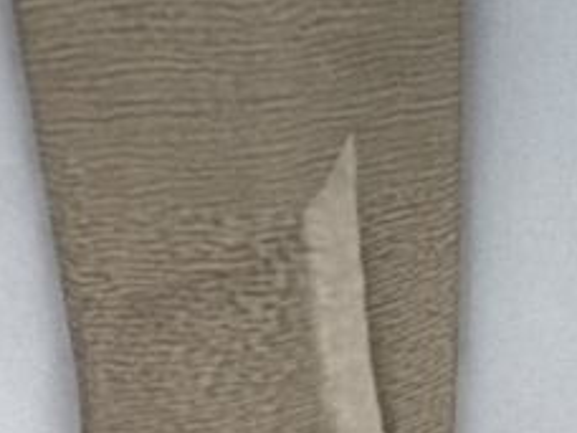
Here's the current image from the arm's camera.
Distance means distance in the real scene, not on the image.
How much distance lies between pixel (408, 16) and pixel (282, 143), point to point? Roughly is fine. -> 0.04 meters
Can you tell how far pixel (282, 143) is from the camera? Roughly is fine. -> 0.16 meters
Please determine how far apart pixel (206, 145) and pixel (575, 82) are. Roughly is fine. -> 0.09 meters
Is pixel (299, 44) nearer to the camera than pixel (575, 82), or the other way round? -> pixel (299, 44)
